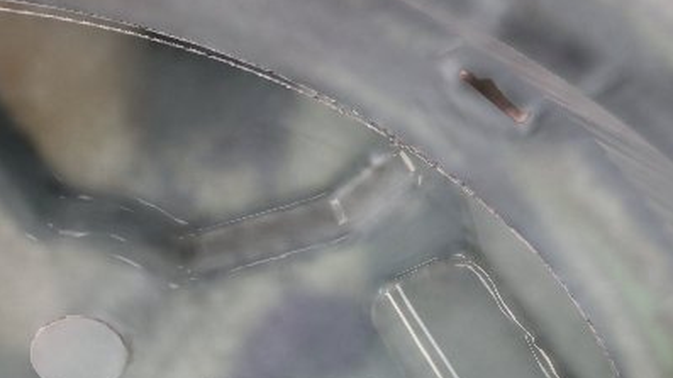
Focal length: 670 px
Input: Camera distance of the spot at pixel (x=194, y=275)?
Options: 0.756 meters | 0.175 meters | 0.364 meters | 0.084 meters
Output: 0.175 meters
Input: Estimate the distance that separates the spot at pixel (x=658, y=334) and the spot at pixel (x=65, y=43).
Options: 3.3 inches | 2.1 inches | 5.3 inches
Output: 5.3 inches
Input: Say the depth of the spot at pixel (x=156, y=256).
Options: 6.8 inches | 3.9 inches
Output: 6.8 inches
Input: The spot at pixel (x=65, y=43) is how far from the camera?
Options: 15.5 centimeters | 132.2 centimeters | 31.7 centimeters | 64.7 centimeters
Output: 15.5 centimeters
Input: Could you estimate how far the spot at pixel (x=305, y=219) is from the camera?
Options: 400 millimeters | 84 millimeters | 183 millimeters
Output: 183 millimeters
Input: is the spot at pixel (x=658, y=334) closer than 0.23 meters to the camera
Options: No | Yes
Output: Yes
